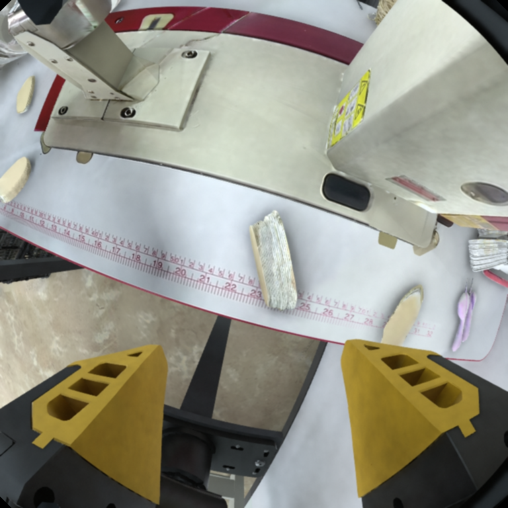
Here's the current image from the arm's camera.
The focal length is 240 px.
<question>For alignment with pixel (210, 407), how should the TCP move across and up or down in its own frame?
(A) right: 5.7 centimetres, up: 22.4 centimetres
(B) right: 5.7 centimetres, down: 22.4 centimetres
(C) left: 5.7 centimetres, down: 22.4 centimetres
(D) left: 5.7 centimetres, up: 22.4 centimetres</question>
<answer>C</answer>
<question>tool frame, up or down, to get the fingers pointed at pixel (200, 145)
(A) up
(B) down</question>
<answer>A</answer>
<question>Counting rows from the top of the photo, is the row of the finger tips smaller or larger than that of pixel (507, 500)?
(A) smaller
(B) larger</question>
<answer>A</answer>
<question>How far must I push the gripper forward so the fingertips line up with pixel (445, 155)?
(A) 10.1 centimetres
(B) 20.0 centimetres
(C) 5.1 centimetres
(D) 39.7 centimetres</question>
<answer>C</answer>
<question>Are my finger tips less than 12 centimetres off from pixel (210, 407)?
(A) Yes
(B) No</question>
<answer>B</answer>
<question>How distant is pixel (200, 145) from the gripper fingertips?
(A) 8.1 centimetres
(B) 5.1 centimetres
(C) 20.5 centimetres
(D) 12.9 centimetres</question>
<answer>C</answer>
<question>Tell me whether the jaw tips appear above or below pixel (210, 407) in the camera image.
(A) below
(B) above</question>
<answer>B</answer>
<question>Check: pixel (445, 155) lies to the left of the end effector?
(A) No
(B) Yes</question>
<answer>A</answer>
